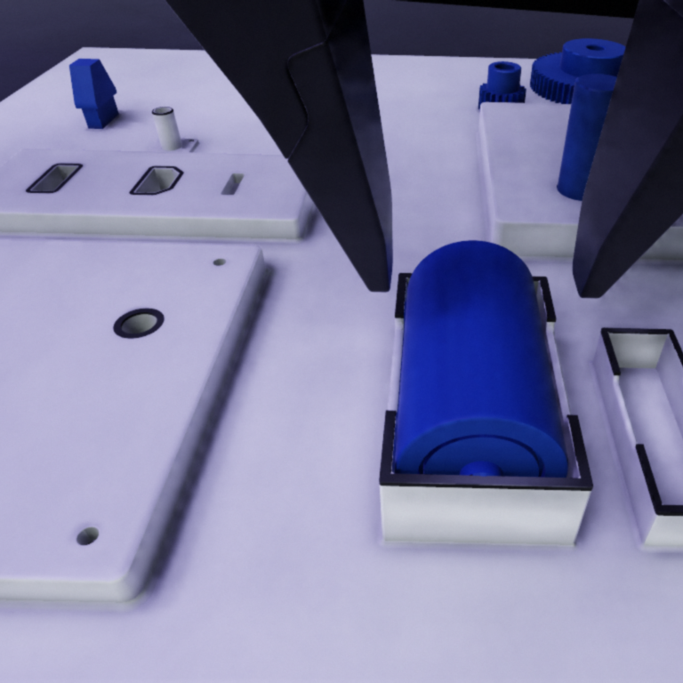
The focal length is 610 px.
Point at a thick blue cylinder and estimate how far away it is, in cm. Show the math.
Location: (456, 333)
Endpoints: (403, 357), (548, 359)
Apparent span = sqrt((548 - 403)^2 + (359 - 357)^2) = 145 px
True span ≈ 3.0 cm
Distance from the camera = focal length * true span / apparent span = 610 * 3.0 / 145 = 12.6 cm
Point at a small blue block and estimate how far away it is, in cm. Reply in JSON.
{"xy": [87, 92], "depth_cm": 26.4}
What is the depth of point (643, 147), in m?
0.091
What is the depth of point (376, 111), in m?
0.106
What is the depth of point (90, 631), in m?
0.109
